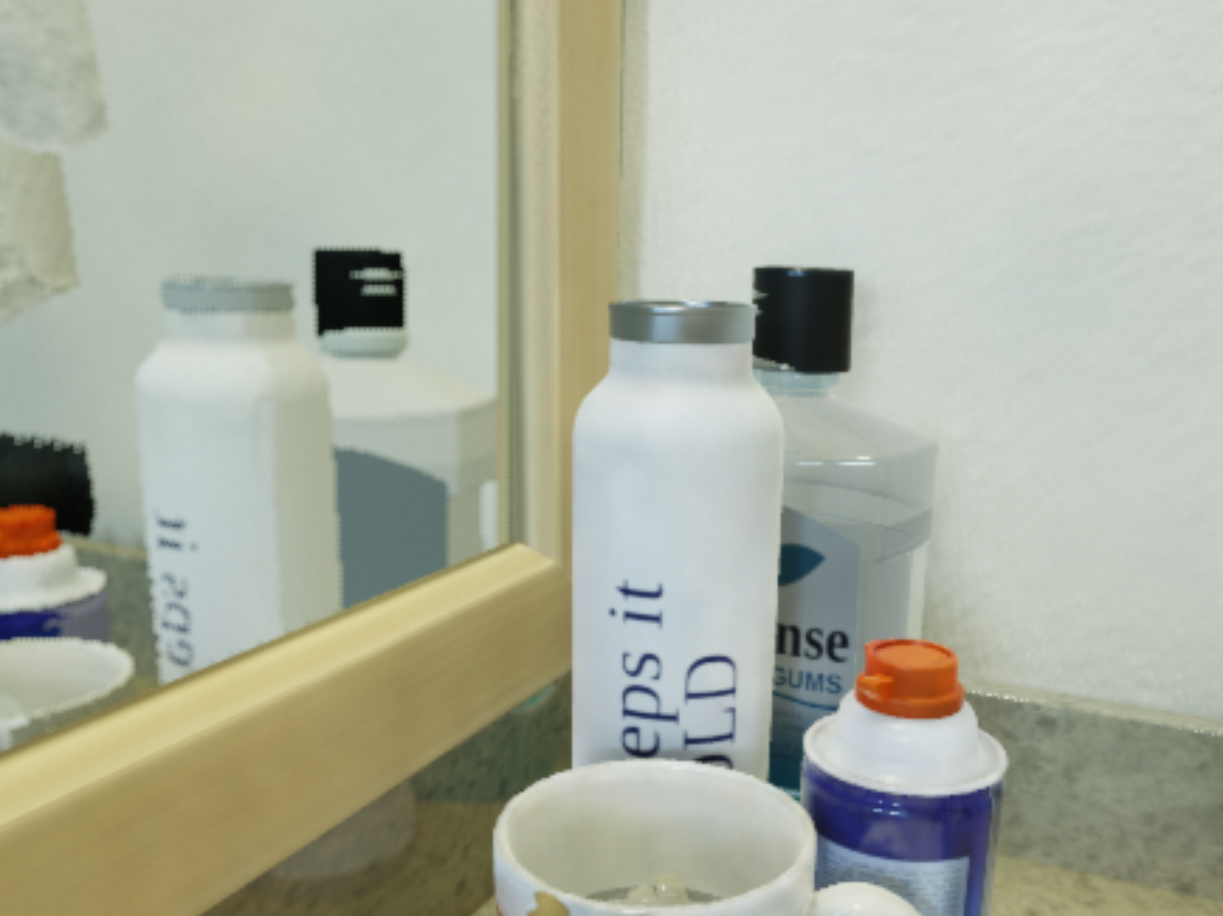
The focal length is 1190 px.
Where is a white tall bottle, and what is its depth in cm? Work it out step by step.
Pixel: (674, 632)
Opposite edges: (572, 539), (779, 539)
Size in pixels = 779 - 572 = 207 px
Real size ≈ 7.1 cm
Depth = focal length · real size / size in pixels = 1190 · 7.1 / 207 = 40.8 cm
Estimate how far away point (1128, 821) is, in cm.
53.0
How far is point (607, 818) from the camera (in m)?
0.388
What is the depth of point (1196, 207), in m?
0.484
